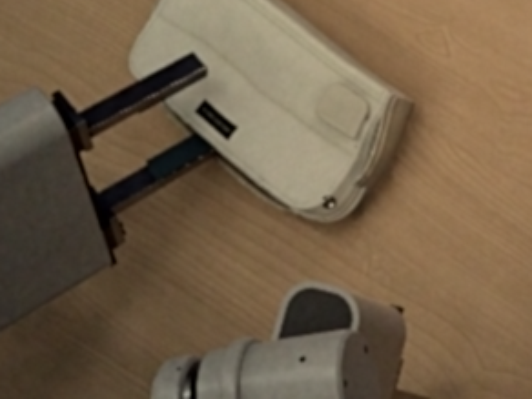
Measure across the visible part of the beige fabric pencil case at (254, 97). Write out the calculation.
Physical size ≈ 10.3 cm
Edge pixels: (216, 147), (311, 23)
Apparent size = sqrt((311 - 216)^2 + (147 - 23)^2) = 156 px
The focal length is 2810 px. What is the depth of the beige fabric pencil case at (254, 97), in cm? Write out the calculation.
Depth = focal length * physical size / apparent size = 2810 * 10.3 / 156 = 185.5 cm
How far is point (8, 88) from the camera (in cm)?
203.3
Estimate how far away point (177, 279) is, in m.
1.903
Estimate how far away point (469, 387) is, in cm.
175.5
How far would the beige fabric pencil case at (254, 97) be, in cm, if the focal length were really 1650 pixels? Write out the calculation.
Depth = focal length * physical size / apparent size = 1650 * 10.3 / 156 = 108.9 cm
